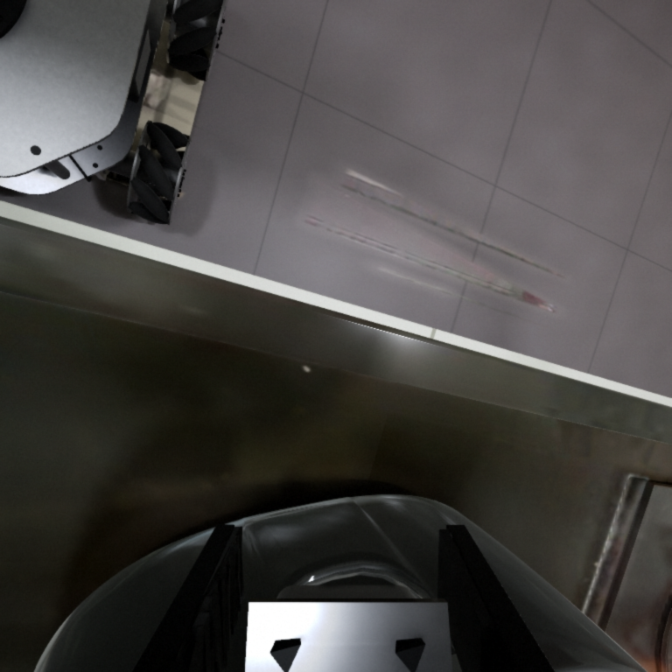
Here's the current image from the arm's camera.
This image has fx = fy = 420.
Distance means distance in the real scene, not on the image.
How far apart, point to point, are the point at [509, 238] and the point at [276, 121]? 0.747 m
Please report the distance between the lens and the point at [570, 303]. 1.398 m
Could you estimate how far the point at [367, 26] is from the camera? 1.028 m
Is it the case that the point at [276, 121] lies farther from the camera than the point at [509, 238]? nope
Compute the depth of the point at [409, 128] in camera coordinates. 1.105 m
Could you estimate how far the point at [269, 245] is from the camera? 1.027 m
